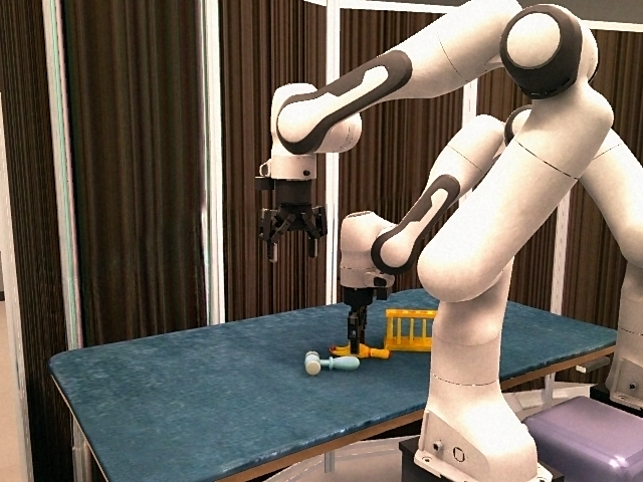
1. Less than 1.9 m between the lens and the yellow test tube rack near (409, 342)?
Yes
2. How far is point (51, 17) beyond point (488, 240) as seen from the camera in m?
~0.87 m
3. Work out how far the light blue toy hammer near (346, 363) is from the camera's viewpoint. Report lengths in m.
~1.31 m
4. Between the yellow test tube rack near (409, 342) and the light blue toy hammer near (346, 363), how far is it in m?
~0.23 m
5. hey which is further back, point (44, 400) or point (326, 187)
Point (326, 187)
